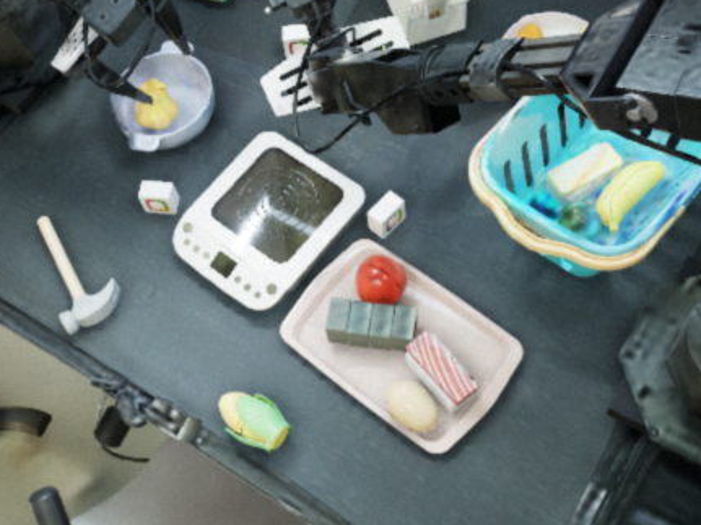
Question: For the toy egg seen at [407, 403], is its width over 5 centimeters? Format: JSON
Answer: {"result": false}

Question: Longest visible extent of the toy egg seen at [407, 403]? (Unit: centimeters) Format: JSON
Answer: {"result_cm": 5.8}

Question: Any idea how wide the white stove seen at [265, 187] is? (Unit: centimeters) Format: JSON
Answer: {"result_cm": 18.5}

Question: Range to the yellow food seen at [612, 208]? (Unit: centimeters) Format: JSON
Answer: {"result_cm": 99.5}

